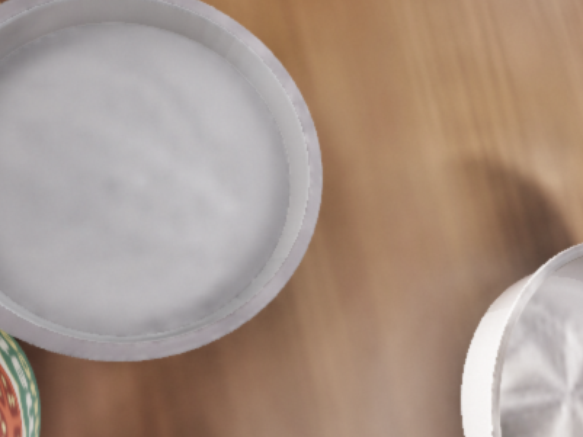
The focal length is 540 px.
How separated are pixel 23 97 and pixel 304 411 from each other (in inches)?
3.91

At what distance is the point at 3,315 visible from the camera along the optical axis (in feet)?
0.266

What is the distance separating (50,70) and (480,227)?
13.1cm

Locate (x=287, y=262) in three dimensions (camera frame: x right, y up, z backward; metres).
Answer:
(-0.001, -0.008, -0.096)

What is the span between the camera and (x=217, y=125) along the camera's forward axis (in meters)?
0.105

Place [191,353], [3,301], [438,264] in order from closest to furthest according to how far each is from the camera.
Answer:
[3,301]
[191,353]
[438,264]

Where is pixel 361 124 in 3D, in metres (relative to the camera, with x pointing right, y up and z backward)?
(0.022, 0.029, -0.165)

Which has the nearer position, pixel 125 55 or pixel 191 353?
pixel 125 55

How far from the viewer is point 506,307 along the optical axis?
0.496 feet

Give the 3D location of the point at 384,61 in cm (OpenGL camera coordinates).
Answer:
(3.0, 5.1, -17.2)

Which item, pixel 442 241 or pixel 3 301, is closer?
pixel 3 301

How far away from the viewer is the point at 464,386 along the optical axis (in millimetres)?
154

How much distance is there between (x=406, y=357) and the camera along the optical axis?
0.156 m

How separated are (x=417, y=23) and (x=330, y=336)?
10.7 centimetres

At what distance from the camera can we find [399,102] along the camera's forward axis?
6.73 inches

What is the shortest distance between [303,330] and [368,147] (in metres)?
0.058

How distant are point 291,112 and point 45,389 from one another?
0.084 m

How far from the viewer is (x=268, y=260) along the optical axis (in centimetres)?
10.4

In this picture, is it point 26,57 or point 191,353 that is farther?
point 191,353

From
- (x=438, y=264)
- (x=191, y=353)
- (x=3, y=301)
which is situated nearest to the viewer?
(x=3, y=301)

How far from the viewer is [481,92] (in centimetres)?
18.3

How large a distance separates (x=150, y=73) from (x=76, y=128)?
0.055ft

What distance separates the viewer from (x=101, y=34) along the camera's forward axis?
0.101 meters
